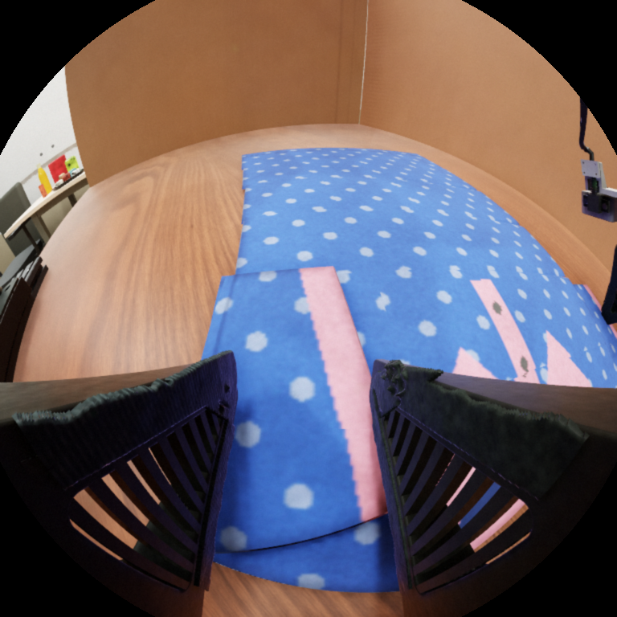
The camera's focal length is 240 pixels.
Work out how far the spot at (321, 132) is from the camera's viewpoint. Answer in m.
0.423 meters
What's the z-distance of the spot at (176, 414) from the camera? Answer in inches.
1.3 inches
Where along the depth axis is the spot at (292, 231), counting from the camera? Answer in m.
0.143 meters
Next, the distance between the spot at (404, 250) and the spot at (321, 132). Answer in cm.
45.7 centimeters
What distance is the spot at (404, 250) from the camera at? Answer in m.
0.132 meters
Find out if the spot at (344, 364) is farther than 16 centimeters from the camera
No
